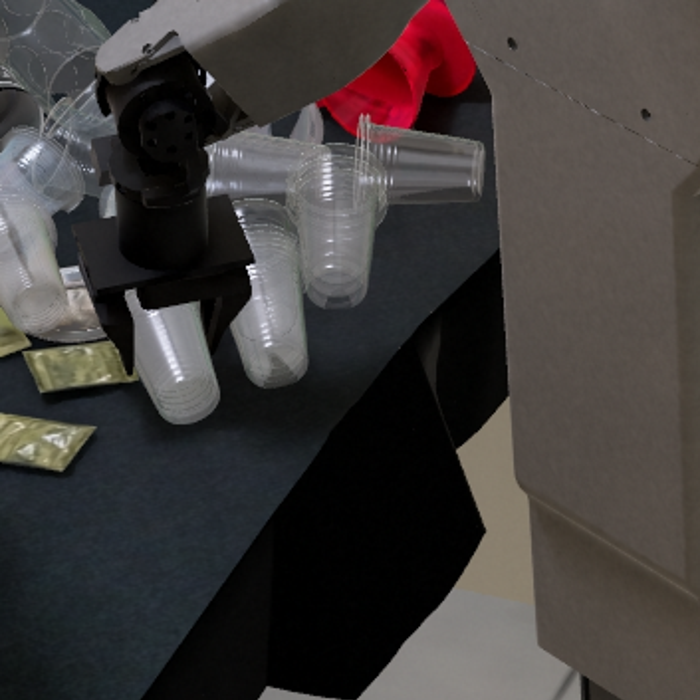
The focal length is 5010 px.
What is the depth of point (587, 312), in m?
2.748
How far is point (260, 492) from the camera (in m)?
3.150
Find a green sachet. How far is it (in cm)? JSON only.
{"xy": [36, 447], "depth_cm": 318.7}
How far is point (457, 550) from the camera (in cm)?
331.5
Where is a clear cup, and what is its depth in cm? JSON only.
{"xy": [427, 177], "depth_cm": 338.9}
